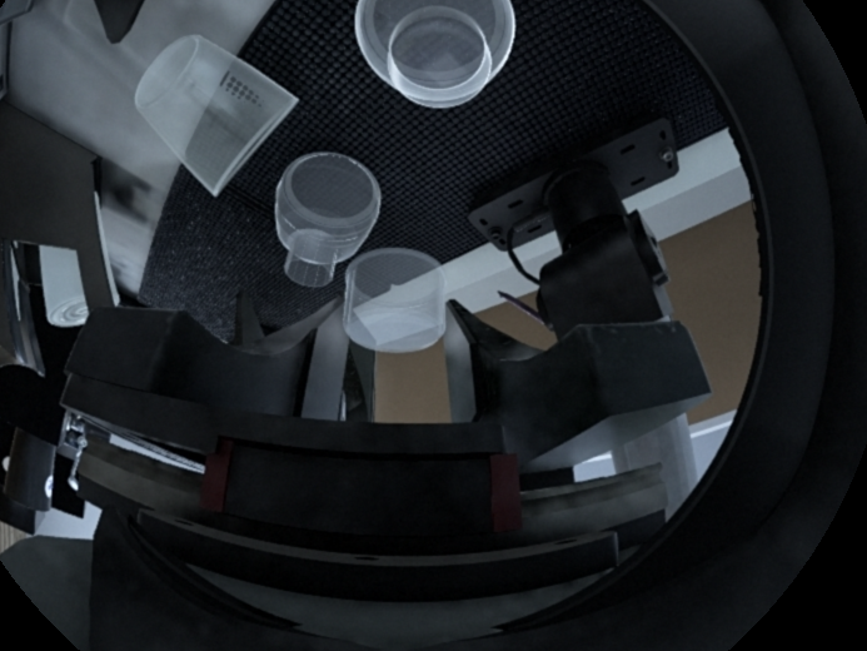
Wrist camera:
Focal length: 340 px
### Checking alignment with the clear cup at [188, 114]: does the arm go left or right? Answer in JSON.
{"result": "left"}

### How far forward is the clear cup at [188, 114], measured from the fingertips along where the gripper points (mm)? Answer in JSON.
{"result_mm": 85}

